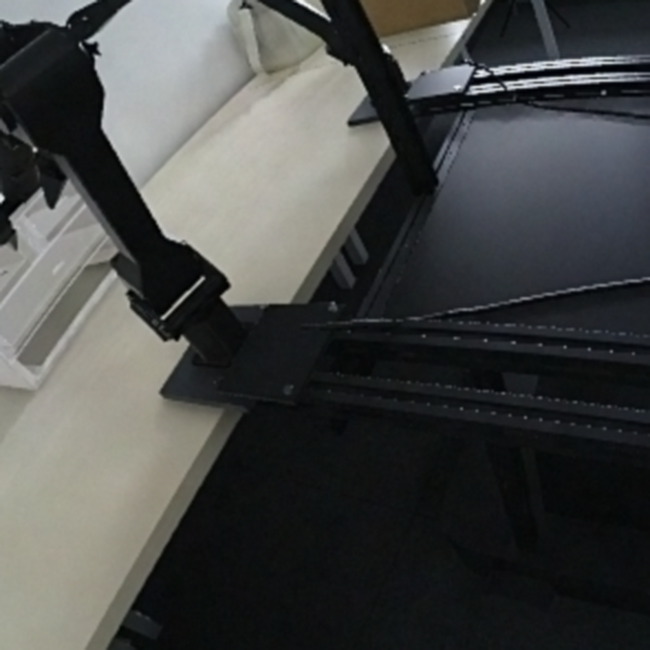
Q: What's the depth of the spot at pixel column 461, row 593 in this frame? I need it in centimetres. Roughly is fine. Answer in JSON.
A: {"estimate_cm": 101}
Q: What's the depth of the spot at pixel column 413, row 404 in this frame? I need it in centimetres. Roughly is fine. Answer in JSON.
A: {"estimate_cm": 44}
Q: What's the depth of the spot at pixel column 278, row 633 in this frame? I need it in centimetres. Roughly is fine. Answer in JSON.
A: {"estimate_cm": 111}
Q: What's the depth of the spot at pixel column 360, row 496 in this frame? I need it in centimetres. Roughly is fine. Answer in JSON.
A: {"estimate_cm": 129}
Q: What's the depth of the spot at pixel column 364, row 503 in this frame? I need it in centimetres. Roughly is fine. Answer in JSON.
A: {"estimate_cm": 127}
